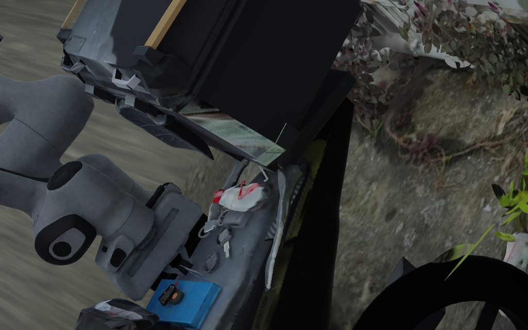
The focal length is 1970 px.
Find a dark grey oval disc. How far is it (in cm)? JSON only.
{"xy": [211, 261], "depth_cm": 343.1}
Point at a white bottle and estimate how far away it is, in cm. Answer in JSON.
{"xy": [252, 199], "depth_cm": 338.1}
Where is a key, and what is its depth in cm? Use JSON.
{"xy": [221, 236], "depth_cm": 343.5}
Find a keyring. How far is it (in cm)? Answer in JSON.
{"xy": [209, 225], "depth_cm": 349.6}
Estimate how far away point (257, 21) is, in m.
3.155
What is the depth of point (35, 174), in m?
3.534
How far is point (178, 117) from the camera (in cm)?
323.2
